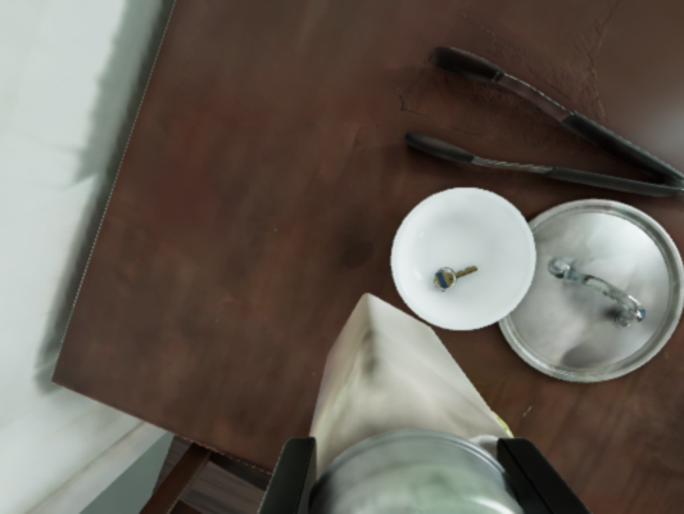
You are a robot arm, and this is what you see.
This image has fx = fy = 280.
[INFO] point 9,325 → point 497,294 length (millimetres): 505
[INFO] sensor-to-steel pot lid near 617,319 distance (millimetres): 270
[INFO] distance camera to point 497,294 (millimetres): 276
[INFO] the white bowl near 502,264 depth (from camera) (millimetres): 282
[INFO] spatial distance point 353,424 to point 679,144 (millimetres): 425
